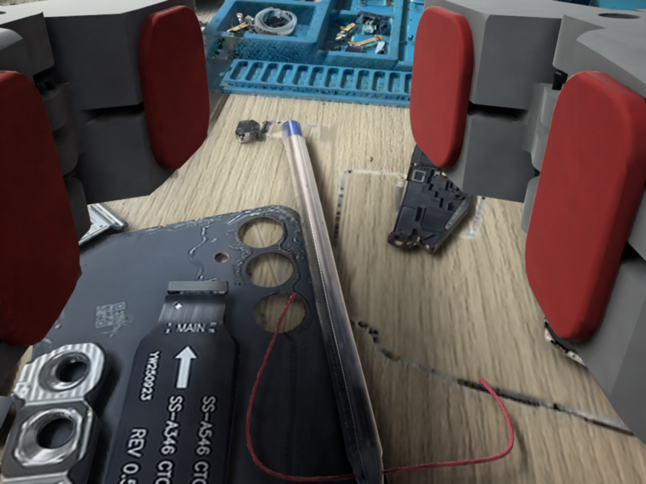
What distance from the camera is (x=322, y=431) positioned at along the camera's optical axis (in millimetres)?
120

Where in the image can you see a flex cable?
(184,423)

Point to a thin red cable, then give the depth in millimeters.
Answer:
[342, 476], 111 millimeters

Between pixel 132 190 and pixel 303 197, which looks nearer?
pixel 132 190

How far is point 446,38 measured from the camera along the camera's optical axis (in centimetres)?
10.8

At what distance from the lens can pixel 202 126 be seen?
130 millimetres

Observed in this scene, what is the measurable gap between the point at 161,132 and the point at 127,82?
12mm

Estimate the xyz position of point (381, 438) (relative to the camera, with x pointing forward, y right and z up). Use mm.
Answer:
(121, 13, -43)

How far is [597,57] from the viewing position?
0.065 m

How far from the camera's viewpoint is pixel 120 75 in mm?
99

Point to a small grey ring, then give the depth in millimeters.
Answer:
[264, 14], 255 millimeters

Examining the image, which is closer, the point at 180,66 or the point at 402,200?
the point at 180,66

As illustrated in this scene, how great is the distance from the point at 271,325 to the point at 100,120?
0.066 meters

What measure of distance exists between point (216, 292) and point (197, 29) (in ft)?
0.211

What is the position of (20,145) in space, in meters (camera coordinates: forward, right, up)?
(0.064, -0.035, 0.011)

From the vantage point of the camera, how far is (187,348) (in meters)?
0.133

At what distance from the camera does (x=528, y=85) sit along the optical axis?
0.098 meters

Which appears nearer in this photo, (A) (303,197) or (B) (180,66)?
(B) (180,66)

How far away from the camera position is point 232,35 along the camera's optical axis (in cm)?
24.0

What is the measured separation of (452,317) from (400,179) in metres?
0.059

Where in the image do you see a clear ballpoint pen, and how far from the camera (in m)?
[370, 464], 0.106 m
